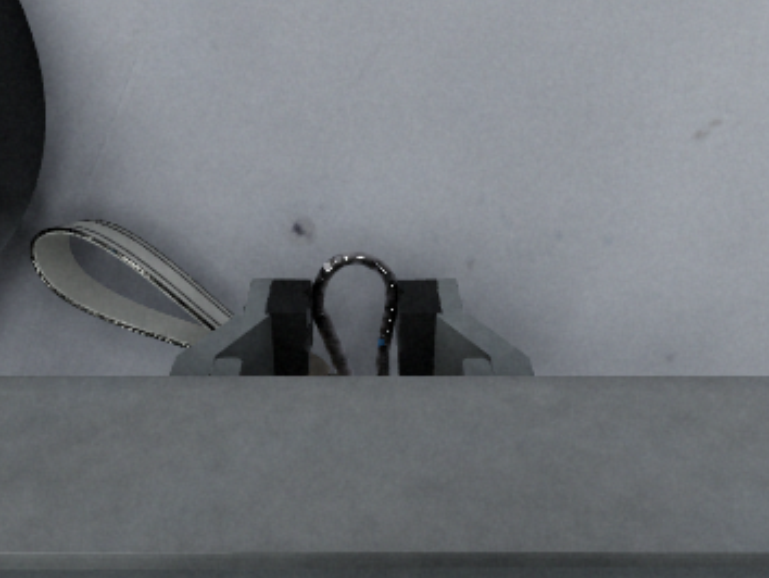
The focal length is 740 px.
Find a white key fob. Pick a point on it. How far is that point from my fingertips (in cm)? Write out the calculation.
Where the fingertips would meet: pixel (354, 299), depth ≈ 18.6 cm
White key fob: pixel (190, 296), depth ≈ 19.6 cm
Ahead = object depth − fingertip depth = 19.6 − 18.6 = 1.0 cm
Right of the fingertips ≈ -4.4 cm
Down from the fingertips ≈ 0.1 cm
Total distance = √(ahead² + right² + down²) = √(1.0² + (-4.4)² + 0.1²) = 4.5 cm
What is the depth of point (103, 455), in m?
0.115
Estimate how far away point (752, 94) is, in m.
0.194
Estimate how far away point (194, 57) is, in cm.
19.4
